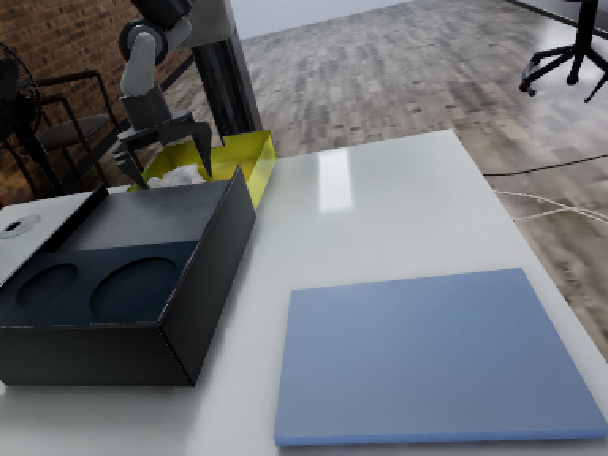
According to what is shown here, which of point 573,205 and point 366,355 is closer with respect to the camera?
point 366,355

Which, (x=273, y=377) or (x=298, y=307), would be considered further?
(x=298, y=307)

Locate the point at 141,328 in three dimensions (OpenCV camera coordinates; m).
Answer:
(-0.122, 0.076, 0.311)

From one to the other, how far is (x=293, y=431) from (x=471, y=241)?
10.28 inches

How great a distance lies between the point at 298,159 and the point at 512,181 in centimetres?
147.1

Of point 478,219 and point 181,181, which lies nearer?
point 478,219

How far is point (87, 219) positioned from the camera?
0.509m

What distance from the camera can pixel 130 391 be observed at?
0.360 meters

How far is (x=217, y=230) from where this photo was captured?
0.424 metres

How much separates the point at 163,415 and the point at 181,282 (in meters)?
0.107

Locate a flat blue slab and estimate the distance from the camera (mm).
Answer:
(391, 347), 334 mm

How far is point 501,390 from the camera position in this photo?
0.289 metres

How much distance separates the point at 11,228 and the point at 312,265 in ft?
1.841

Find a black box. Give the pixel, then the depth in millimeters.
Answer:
[132, 293], 357 millimeters

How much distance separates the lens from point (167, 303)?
0.324m

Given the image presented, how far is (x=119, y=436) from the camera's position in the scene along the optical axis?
32.7 centimetres

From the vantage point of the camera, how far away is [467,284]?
0.373 metres

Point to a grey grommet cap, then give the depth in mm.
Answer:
(27, 225), 671 mm

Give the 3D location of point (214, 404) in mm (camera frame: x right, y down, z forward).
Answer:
(-72, 142, 334)

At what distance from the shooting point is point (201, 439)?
0.312 metres
